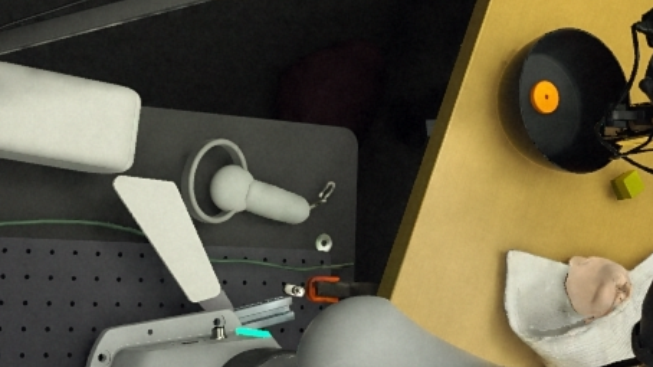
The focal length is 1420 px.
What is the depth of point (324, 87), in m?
2.54
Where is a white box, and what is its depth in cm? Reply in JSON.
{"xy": [22, 95], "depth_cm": 135.5}
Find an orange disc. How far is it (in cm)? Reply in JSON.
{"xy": [540, 100], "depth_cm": 168.6}
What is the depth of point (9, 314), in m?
1.40
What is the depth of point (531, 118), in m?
1.69
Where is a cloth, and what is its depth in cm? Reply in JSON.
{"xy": [612, 281], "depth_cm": 166.8}
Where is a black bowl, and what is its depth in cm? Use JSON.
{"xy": [540, 143], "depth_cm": 168.8}
